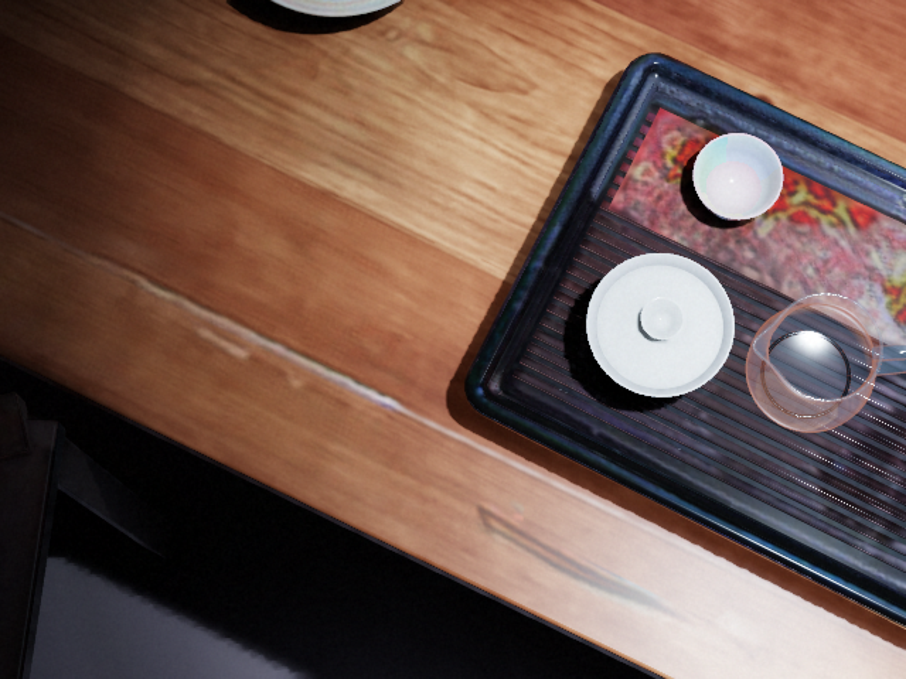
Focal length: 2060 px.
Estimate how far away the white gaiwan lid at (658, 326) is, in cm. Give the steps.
Physical span ≈ 7.7 cm
Opposite edges: (596, 326), (723, 326)
Span in the image = 723 - 596 = 127 px
Depth = focal length × physical span / span in the image = 2060 × 7.7 / 127 = 124.9 cm
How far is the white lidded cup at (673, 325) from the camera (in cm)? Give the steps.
Physical span ≈ 9.0 cm
Opposite edges: (586, 325), (734, 325)
Span in the image = 734 - 586 = 148 px
Depth = focal length × physical span / span in the image = 2060 × 9.0 / 148 = 125.3 cm
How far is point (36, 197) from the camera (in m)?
1.375
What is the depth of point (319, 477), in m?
1.332
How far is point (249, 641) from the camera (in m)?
1.986
